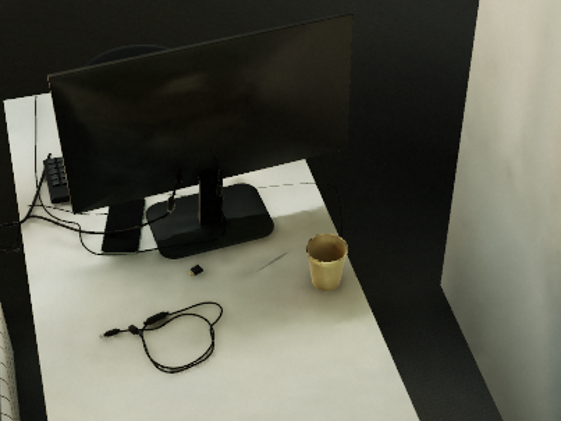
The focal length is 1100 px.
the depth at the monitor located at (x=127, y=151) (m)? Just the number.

1.98

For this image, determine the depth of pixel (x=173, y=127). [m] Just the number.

1.98

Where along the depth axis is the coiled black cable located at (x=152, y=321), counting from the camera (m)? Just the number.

1.97

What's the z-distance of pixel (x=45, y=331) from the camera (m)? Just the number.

1.97

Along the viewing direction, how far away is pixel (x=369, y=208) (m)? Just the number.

3.30

